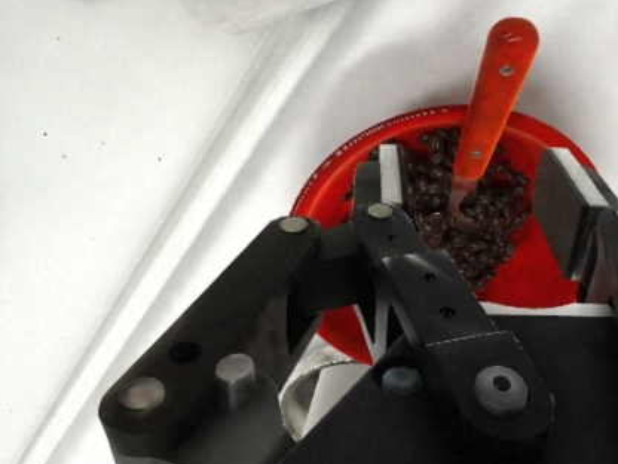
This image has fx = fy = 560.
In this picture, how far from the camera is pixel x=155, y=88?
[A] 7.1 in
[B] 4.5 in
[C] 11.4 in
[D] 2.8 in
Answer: [C] 11.4 in
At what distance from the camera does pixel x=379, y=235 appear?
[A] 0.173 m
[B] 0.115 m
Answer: [B] 0.115 m
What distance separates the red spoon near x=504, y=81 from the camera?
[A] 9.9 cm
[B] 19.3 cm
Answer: [B] 19.3 cm
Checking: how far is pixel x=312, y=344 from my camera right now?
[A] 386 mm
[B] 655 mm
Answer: [A] 386 mm
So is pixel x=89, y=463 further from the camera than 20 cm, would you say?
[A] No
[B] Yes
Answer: [B] Yes
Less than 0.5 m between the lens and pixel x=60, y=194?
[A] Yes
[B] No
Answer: [A] Yes
